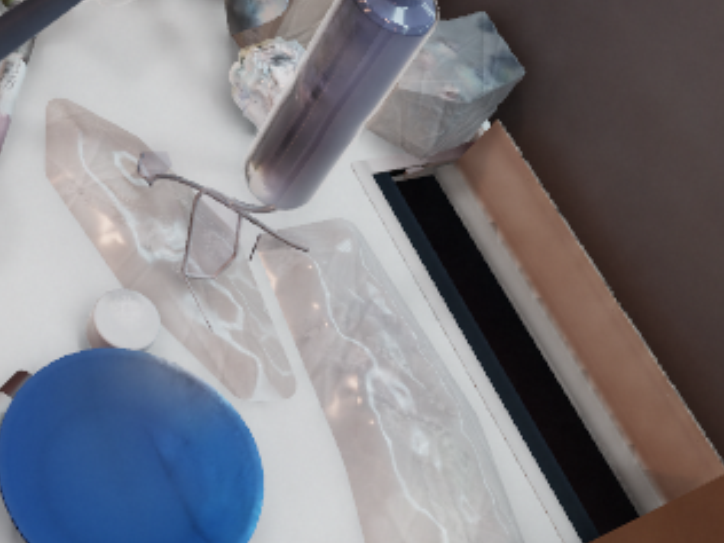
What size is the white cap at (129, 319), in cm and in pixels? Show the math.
True size ~ 4.5 cm
Opposite edges: (89, 316), (159, 322)
Size in the image = sqrt((159 - 89)**2 + (322 - 316)**2) = 70 px
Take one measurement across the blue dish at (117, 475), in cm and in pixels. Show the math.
True size ~ 15.6 cm
Opposite edges: (4, 412), (251, 536)
Size in the image = sqrt((251 - 4)**2 + (536 - 412)**2) = 276 px
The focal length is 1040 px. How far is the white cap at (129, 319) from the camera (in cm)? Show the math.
Distance = focal length * true size / size in the image = 1040 * 4.5 / 70 = 66.9 cm
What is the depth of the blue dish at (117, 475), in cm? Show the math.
Distance = focal length * true size / size in the image = 1040 * 15.6 / 276 = 58.8 cm
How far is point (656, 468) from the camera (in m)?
0.748
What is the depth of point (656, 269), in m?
0.762
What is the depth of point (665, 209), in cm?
74.7
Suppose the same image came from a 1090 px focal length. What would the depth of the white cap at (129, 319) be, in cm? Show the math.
Distance = focal length * true size / size in the image = 1090 * 4.5 / 70 = 70.1 cm
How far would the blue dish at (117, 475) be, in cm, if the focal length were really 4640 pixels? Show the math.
Distance = focal length * true size / size in the image = 4640 * 15.6 / 276 = 262.3 cm
